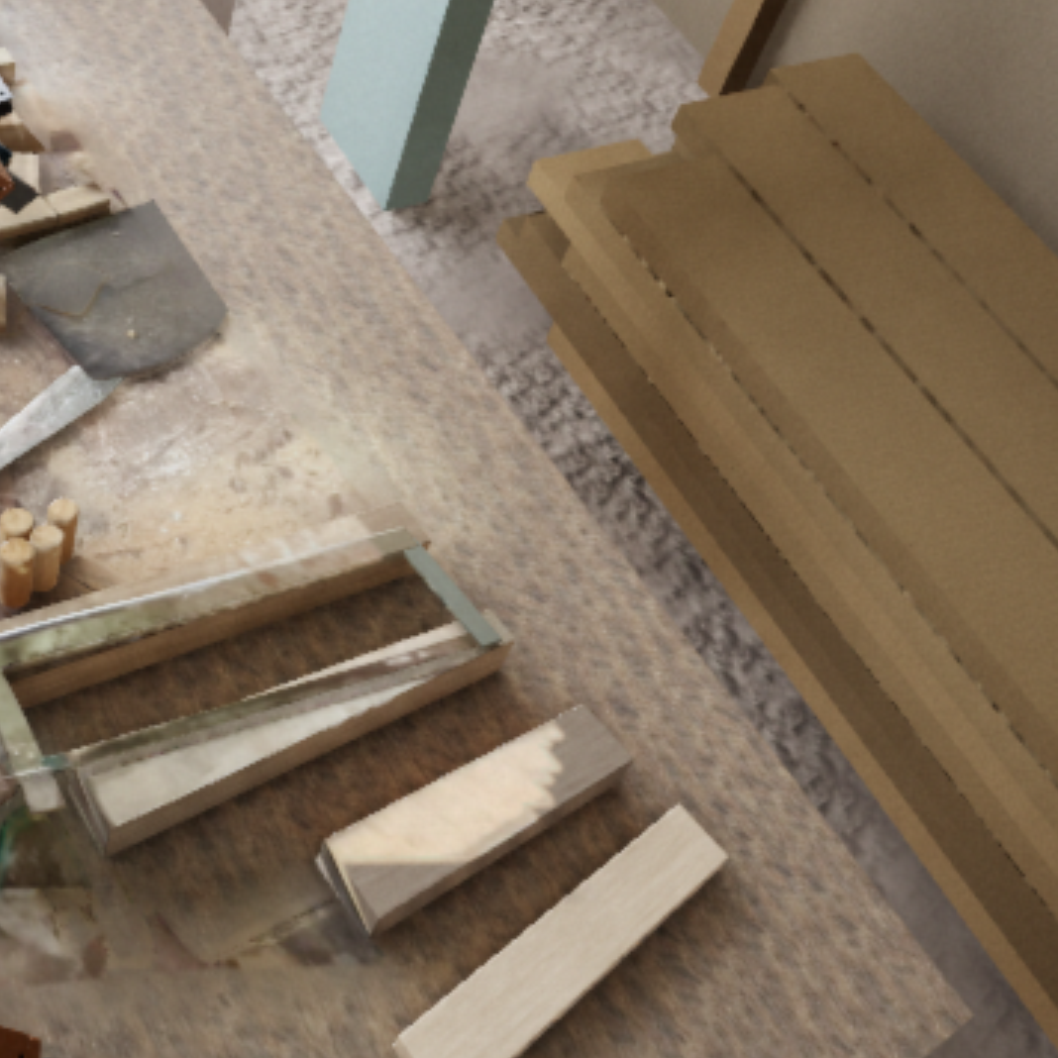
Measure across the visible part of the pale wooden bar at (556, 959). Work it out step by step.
Actual size ~ 4.9 cm
Edge pixels: (529, 929), (587, 992)
Size in the image = sqrt((587 - 529)**2 + (992 - 929)**2) = 86 px
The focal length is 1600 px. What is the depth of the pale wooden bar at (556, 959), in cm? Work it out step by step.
Distance from the camera = focal length * actual size / size in the image = 1600 * 4.9 / 86 = 91.2 cm
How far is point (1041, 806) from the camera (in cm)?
174.3
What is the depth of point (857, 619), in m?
1.932
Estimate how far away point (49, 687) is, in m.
0.980
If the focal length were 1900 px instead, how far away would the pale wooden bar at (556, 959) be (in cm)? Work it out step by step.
Distance from the camera = focal length * actual size / size in the image = 1900 * 4.9 / 86 = 108.3 cm
